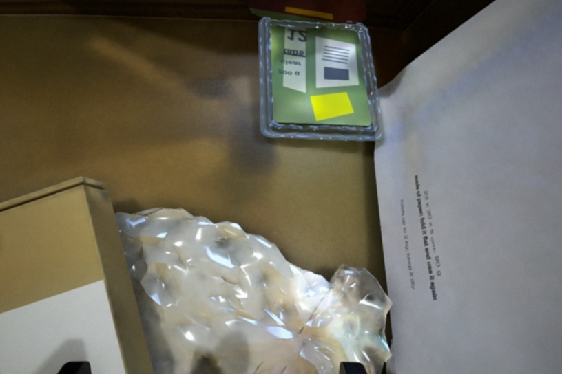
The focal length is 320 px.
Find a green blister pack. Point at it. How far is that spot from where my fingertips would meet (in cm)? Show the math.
Where the fingertips would meet: at (218, 361), depth ~ 11.2 cm
Green blister pack: at (298, 83), depth ~ 22.9 cm
Ahead = object depth - fingertip depth = 22.9 - 11.2 = 11.7 cm
Right of the fingertips ~ 4.6 cm
Down from the fingertips ~ -13.5 cm
Total distance = sqrt(ahead**2 + right**2 + down**2) = sqrt(11.7**2 + 4.6**2 + (-13.5)**2) = 18.4 cm
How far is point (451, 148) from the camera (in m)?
0.176
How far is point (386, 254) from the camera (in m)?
0.202
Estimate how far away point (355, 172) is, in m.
0.234
